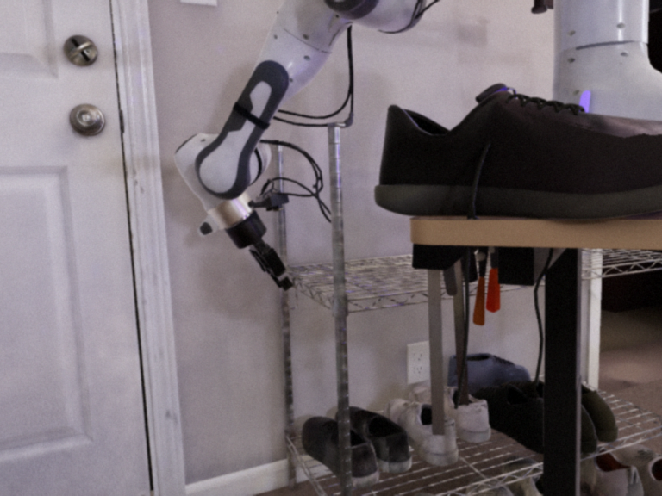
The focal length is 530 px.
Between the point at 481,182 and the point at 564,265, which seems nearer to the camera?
the point at 481,182

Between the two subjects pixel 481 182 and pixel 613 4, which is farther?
pixel 613 4

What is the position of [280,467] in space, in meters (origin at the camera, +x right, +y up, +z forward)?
(-0.130, -0.570, 1.389)

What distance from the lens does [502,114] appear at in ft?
1.388

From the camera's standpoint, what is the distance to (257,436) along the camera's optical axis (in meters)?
1.366

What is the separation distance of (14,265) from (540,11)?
4.135ft

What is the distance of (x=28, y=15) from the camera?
1097mm

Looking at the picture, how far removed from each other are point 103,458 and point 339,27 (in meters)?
1.059

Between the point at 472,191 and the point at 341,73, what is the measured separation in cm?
100.6

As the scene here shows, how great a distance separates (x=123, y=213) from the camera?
1.198 metres

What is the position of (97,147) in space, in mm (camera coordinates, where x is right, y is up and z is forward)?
(-496, 214, 1165)

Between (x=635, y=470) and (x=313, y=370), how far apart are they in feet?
2.632

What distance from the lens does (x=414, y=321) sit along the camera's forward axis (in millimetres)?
1507

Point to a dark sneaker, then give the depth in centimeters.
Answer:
(420, 166), 46.9 centimeters

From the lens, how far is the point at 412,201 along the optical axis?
1.569 feet

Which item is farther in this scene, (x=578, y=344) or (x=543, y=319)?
(x=543, y=319)

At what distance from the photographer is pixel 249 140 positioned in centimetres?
90.6

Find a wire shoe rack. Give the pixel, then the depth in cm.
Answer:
[335, 190], 91.9 cm

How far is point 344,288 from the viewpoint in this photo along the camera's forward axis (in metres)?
0.947
